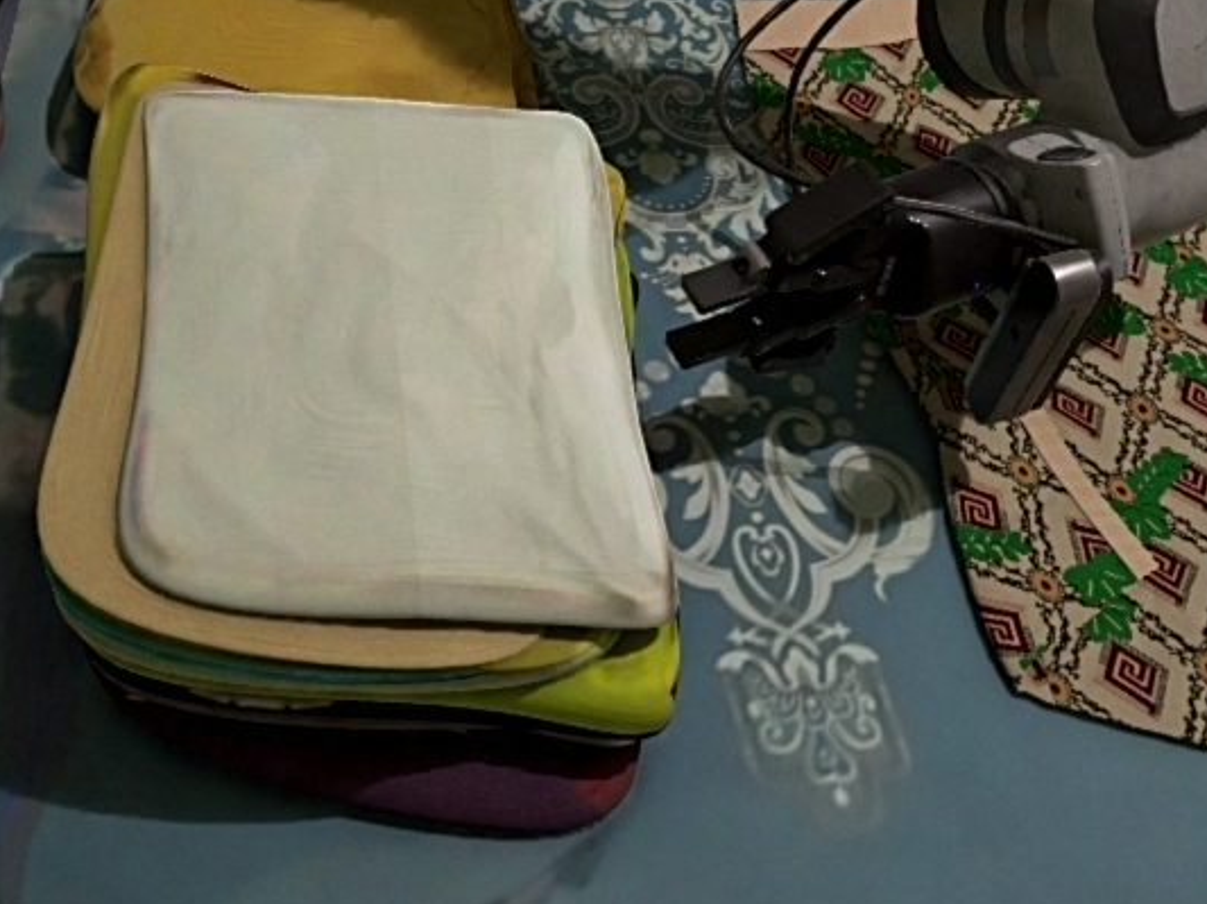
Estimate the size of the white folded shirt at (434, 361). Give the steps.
Real size ≈ 23.0 cm
Edges: (140, 348), (631, 370)
Size in pixels = √((631 − 140)² + (370 − 348)²) = 491 px
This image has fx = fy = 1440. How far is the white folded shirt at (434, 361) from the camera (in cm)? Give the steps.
Distance = focal length × real size / size in pixels = 1440 × 23.0 / 491 = 67.5 cm
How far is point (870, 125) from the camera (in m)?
0.987
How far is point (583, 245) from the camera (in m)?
0.739
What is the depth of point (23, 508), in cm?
75.2
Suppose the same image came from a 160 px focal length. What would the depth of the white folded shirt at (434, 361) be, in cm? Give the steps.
Distance = focal length × real size / size in pixels = 160 × 23.0 / 491 = 7.5 cm
